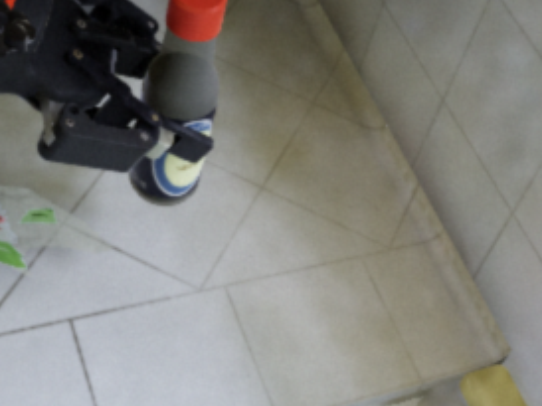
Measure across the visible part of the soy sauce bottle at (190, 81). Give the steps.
True size ≈ 4.4 cm
Edge pixels: (146, 70), (219, 89)
Size in pixels = √((219 − 146)² + (89 − 70)²) = 75 px
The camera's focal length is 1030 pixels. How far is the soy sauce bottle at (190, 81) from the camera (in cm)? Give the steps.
Depth = focal length × true size ÷ size in pixels = 1030 × 4.4 ÷ 75 = 60.4 cm
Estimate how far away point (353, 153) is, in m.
0.850
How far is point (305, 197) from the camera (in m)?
0.807
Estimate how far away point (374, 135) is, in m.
0.867
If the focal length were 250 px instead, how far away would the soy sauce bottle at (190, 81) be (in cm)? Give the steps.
Depth = focal length × true size ÷ size in pixels = 250 × 4.4 ÷ 75 = 14.7 cm
